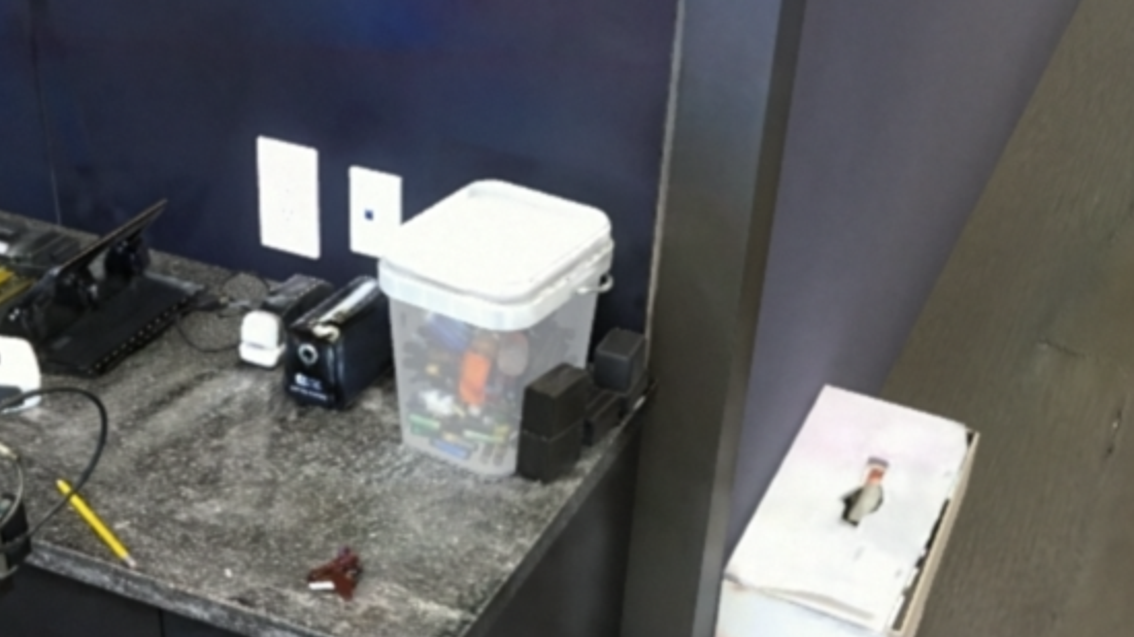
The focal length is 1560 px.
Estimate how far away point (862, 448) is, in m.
2.67
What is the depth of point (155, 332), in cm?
197.8
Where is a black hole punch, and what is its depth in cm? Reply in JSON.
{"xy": [108, 334], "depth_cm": 194.5}
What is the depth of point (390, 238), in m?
1.68
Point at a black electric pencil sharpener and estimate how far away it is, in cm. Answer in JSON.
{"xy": [359, 330], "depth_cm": 185.4}
